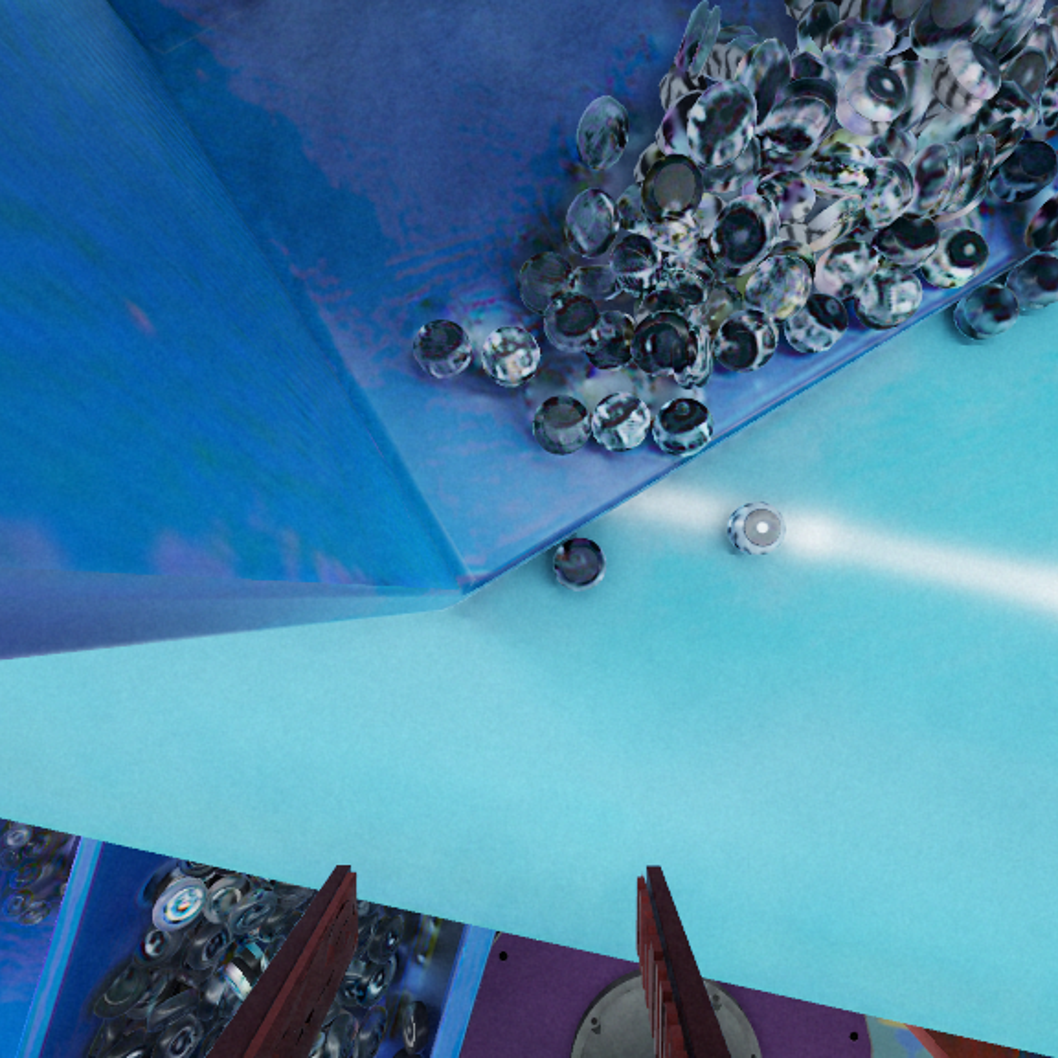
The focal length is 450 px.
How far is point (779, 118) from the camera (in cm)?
15.6
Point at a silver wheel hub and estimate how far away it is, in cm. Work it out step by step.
Location: (768, 531)
Edge pixels: (727, 528), (785, 528)
Apparent size = 785 - 727 = 58 px
Physical size ≈ 2.3 cm
Depth = focal length · physical size / apparent size = 450 · 2.3 / 58 = 17.8 cm
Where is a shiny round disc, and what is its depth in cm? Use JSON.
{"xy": [1031, 291], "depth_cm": 19.4}
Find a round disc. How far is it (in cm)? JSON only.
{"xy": [823, 324], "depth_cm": 17.5}
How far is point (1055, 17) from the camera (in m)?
0.189
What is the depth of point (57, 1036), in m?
0.338
